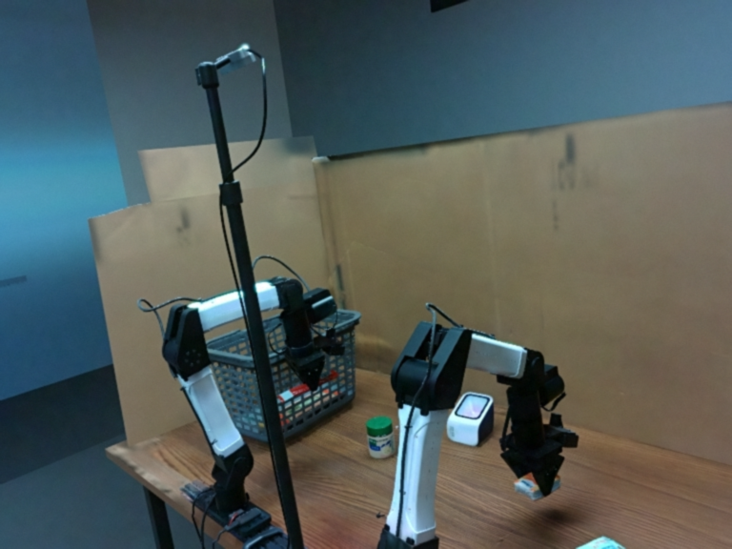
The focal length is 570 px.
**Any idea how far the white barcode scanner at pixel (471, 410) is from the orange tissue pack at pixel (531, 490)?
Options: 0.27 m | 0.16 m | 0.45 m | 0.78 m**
0.45 m

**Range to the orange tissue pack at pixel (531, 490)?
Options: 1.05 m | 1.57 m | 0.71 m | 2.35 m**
1.05 m

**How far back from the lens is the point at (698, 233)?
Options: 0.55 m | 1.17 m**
1.17 m

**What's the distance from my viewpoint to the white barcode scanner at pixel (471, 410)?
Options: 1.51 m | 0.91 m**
1.51 m

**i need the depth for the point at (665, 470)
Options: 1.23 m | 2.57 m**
1.23 m

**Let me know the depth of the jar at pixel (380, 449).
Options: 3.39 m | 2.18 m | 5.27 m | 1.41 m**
1.41 m

